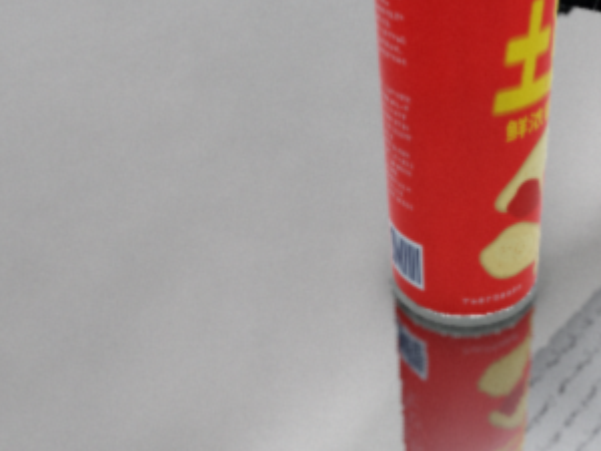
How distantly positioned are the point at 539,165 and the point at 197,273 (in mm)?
174

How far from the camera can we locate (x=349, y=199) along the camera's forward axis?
0.37 metres

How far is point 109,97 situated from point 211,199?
0.19 m

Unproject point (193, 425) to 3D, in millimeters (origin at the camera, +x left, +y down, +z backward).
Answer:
(38, 74, -266)

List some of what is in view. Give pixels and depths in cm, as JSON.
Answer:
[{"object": "red chip can", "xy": [491, 9], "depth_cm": 20.2}]

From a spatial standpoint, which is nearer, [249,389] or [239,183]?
[249,389]

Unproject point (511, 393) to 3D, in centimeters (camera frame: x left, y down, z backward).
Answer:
(-8.1, 6.4, -25.3)

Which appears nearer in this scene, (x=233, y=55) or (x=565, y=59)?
(x=565, y=59)

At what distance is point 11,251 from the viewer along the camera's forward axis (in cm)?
37.6

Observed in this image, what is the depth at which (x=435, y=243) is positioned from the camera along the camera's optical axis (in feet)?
0.86

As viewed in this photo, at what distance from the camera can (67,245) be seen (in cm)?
37.4

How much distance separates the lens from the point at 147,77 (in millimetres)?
555

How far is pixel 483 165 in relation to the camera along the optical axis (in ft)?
0.78

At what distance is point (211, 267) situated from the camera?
13.45 inches

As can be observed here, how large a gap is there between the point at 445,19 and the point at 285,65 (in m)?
0.35

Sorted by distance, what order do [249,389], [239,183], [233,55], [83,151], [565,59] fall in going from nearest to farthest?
[249,389] < [239,183] < [83,151] < [565,59] < [233,55]

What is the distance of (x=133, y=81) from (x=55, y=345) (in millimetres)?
292

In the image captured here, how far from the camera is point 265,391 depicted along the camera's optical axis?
10.76 inches
